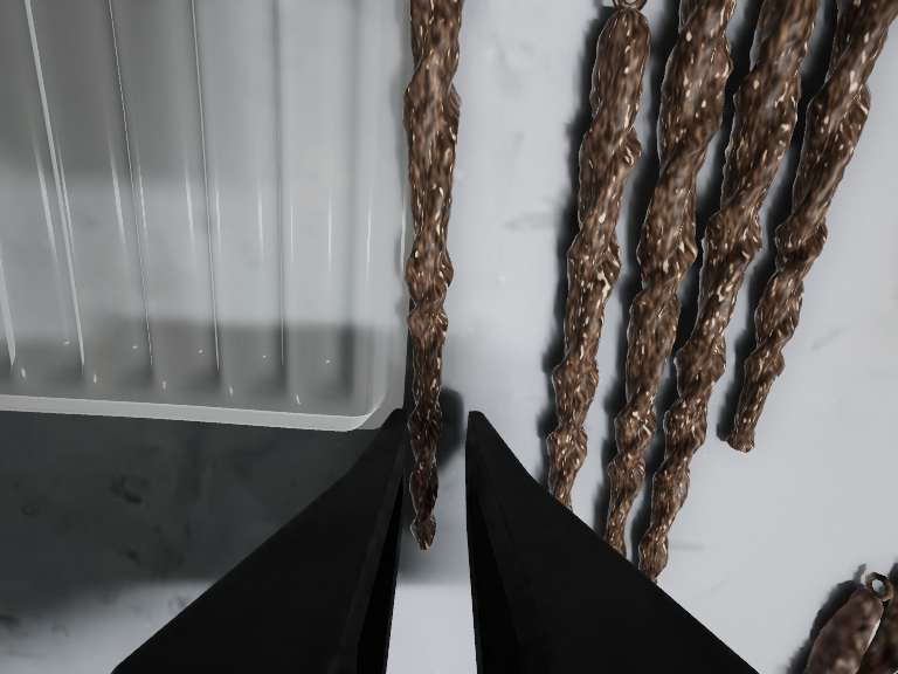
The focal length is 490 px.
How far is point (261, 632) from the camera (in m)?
0.05
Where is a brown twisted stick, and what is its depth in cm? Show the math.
Location: (577, 371)
Endpoints: (568, 249), (619, 257)
Apparent size = sqrt((619 - 568)**2 + (257 - 249)**2) = 52 px
True size ~ 1.1 cm
Distance = focal length * true size / apparent size = 490 * 1.1 / 52 = 10.4 cm
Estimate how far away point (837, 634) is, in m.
0.14
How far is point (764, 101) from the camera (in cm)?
9.4
